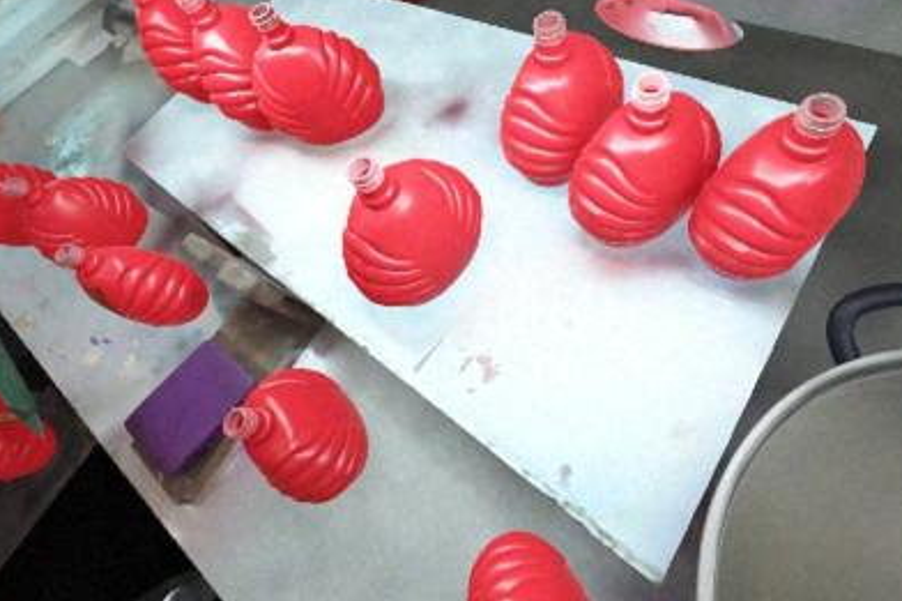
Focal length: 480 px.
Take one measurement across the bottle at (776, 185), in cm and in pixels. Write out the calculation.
True size ≈ 8.4 cm
Edges: (738, 147), (825, 234)
Size in pixels = √((825 - 738)² + (234 - 147)²) = 123 px
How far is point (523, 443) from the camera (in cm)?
37.8
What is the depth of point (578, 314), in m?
0.41
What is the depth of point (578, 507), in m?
0.35
